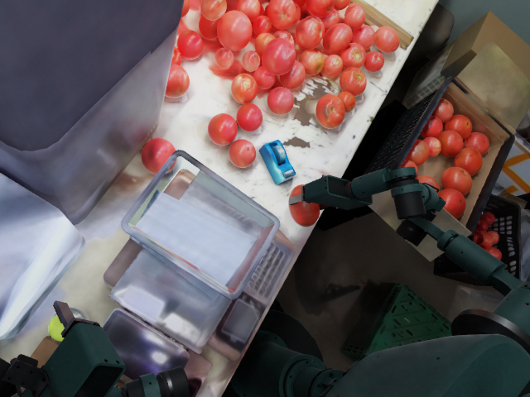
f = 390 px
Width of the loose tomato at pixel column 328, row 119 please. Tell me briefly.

roughly 0.084 m

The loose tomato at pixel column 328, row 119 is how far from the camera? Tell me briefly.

Its depth is about 1.112 m.

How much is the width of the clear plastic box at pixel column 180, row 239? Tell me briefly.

Somewhere near 0.276 m.

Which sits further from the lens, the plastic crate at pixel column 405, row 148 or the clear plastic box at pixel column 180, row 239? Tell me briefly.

The more distant is the plastic crate.

